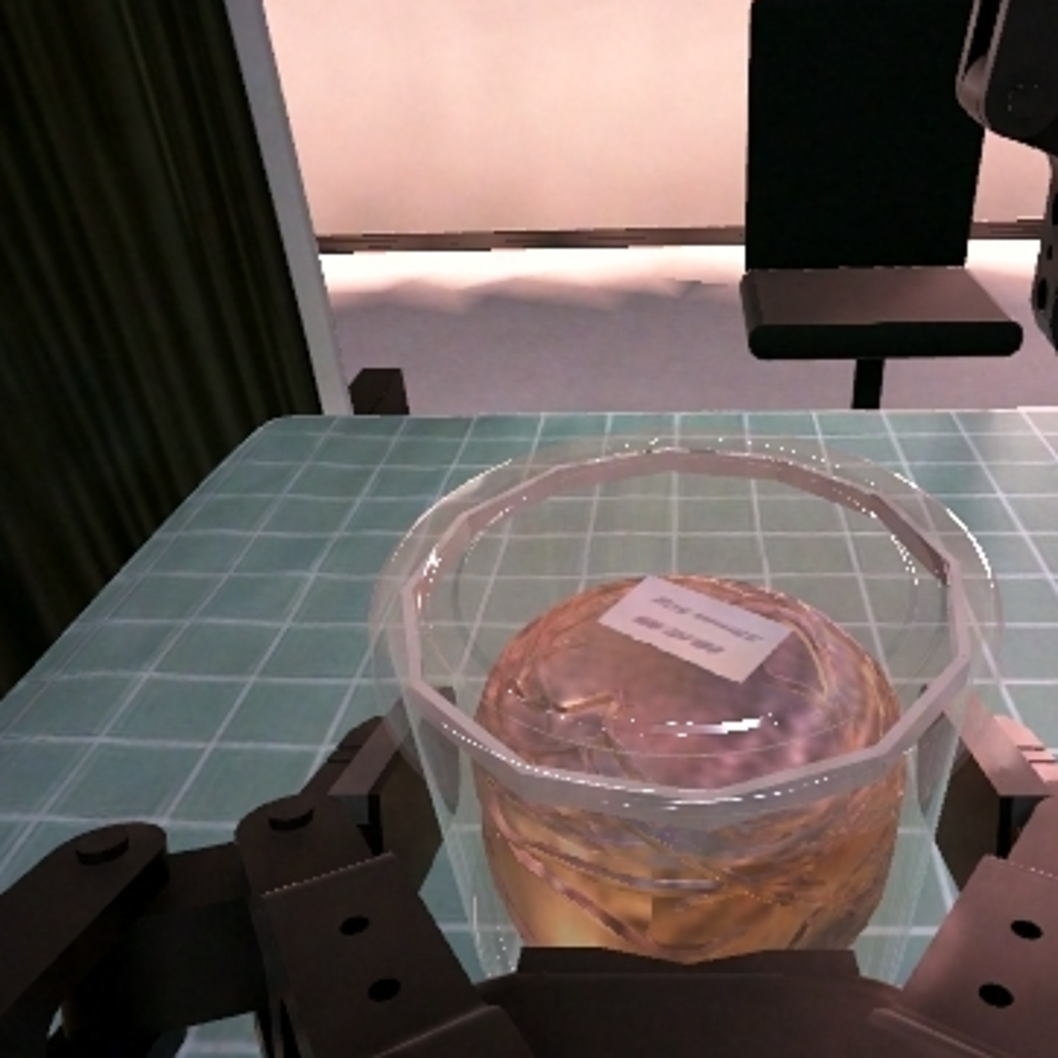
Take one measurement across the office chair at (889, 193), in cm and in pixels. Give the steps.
Real span ≈ 41.9 cm
Endpoints: (745, 213), (978, 181)
Span in the image = √((978 - 745)² + (213 - 181)²) = 235 px
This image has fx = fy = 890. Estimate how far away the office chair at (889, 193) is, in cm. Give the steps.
Distance from the camera = focal length · real span / span in the image = 890 · 41.9 / 235 = 158.7 cm
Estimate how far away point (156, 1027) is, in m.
0.096
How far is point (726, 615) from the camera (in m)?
0.111
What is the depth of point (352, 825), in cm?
10.1
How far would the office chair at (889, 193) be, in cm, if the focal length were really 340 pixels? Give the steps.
Distance from the camera = focal length · real span / span in the image = 340 · 41.9 / 235 = 60.6 cm
